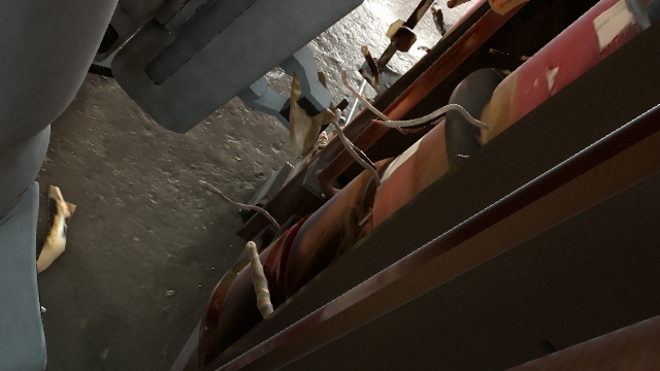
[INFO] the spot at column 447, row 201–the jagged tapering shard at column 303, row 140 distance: 16 cm
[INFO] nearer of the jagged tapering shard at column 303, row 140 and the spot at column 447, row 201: The spot at column 447, row 201
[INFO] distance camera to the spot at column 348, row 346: 33 cm
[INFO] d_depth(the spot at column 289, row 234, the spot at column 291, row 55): 14 cm
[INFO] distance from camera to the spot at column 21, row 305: 18 cm
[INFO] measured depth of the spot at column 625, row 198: 21 cm
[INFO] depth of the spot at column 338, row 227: 41 cm
